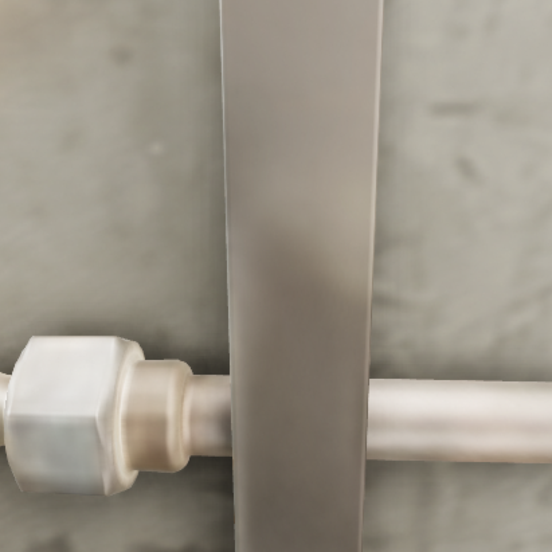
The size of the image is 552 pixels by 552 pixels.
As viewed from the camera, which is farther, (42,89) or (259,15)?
(42,89)

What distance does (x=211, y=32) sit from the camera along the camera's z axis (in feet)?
0.38

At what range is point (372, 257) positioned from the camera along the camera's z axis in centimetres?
9.1

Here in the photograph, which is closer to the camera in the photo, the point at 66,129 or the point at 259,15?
the point at 259,15

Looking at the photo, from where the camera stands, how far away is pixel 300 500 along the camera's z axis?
0.330ft

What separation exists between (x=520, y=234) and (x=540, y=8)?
0.122ft

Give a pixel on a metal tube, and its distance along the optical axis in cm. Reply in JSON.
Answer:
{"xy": [83, 423], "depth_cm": 9.6}

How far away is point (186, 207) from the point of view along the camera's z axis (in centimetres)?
11.9

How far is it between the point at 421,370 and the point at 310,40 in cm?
6.3

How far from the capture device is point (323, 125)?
8.7 cm

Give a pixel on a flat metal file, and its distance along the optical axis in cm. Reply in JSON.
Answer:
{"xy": [308, 149], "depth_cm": 8.8}

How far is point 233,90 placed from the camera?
86 mm

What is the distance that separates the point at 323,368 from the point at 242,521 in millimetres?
29

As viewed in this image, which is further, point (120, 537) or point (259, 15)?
point (120, 537)

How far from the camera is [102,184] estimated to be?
120mm

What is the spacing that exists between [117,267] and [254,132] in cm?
4.6

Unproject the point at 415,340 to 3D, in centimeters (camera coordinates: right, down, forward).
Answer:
(2.5, 1.2, 12.0)

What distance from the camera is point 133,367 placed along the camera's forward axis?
106 millimetres

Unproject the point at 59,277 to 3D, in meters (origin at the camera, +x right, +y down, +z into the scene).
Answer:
(-0.040, 0.000, 0.122)
